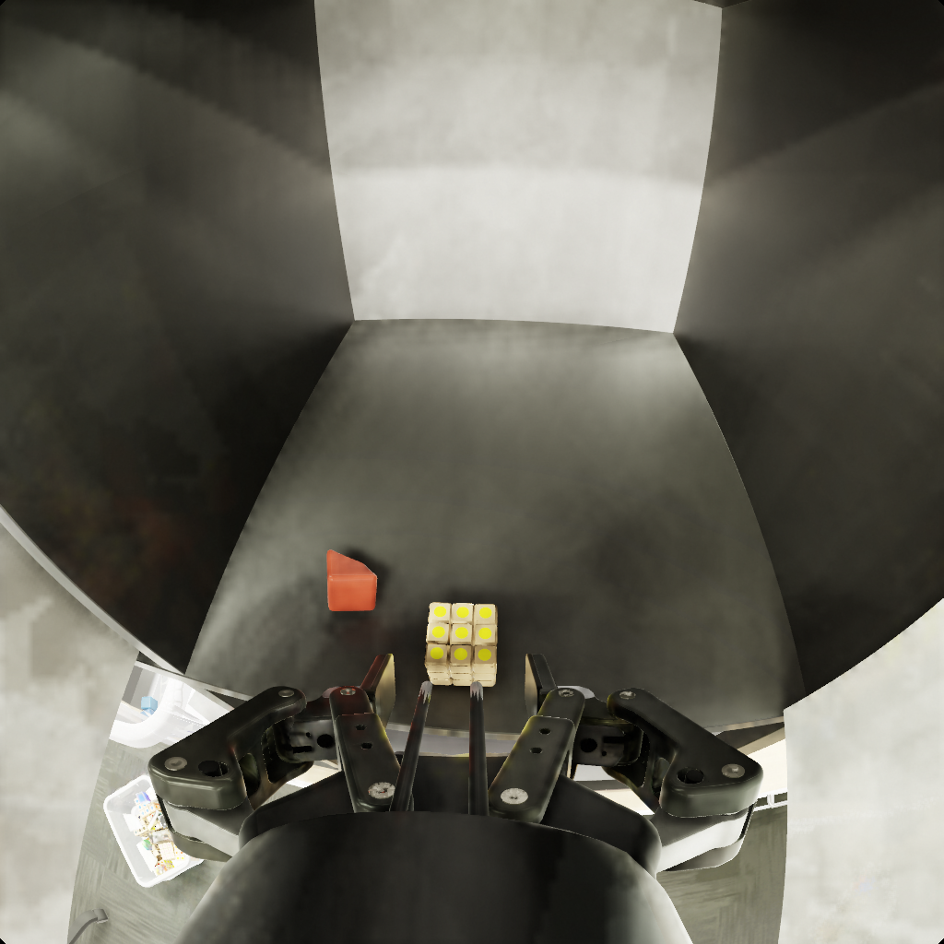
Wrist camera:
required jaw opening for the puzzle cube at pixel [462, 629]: 3 cm
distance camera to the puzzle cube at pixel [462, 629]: 19 cm
